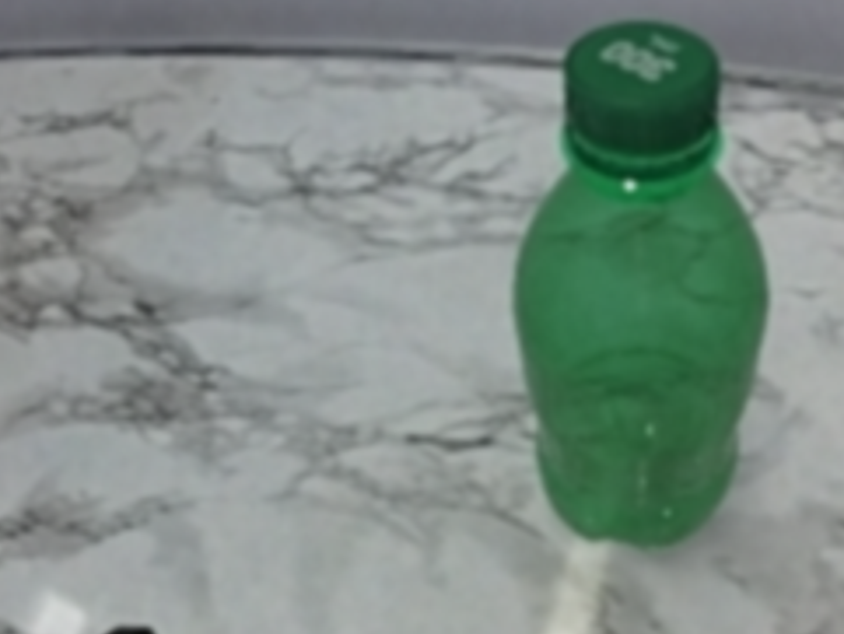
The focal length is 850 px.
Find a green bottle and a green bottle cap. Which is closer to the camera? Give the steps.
Green bottle: at (649, 295), depth: about 16.9 cm
Green bottle cap: at (670, 96), depth: about 14.4 cm
Comparison: 14.4 < 16.9
Closer to the camera: green bottle cap
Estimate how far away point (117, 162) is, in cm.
42.6
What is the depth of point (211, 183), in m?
0.403
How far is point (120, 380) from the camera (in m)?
0.324
